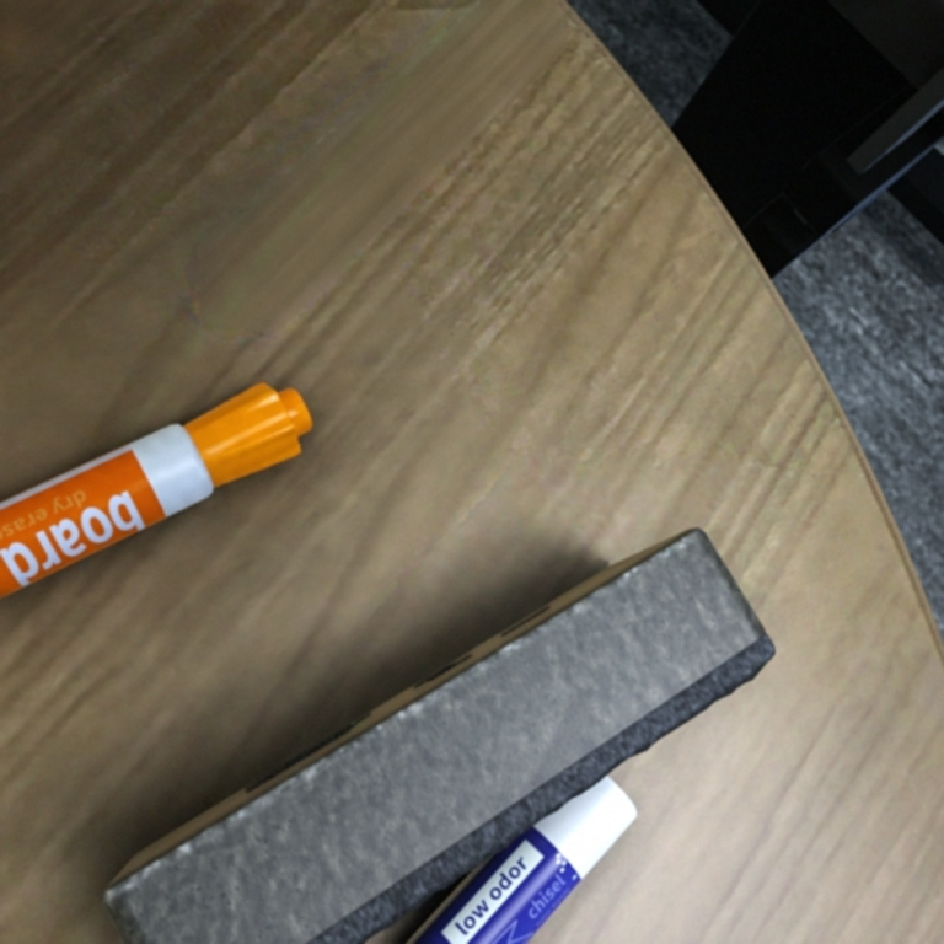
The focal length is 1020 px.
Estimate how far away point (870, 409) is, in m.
1.124
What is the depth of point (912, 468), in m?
1.117
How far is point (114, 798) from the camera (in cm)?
21.0
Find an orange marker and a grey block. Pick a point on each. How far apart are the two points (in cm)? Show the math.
Orange marker: pixel (160, 484), depth ≈ 21.1 cm
Grey block: pixel (561, 697), depth ≈ 18.3 cm
Difference across the image ≈ 8.9 cm
Depth difference = 21.1 - 18.3 = 2.8 cm
Total distance = sqrt(difference across the image^2 + depth difference^2) = sqrt(8.9^2 + 2.8^2) = 9.3 cm
